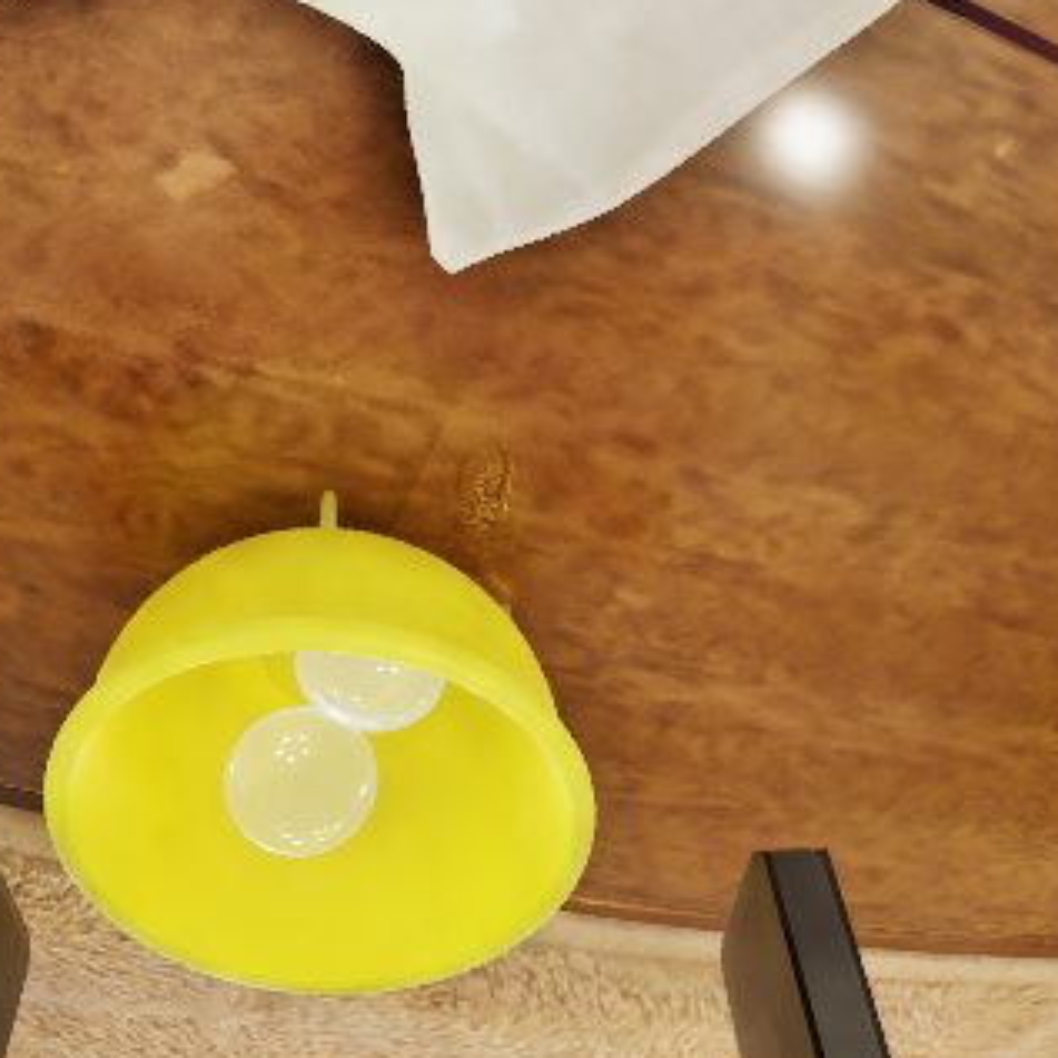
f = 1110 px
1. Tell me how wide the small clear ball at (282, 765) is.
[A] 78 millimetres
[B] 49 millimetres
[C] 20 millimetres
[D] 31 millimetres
C
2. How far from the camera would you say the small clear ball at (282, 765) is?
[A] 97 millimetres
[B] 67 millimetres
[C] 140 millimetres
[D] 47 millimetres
C
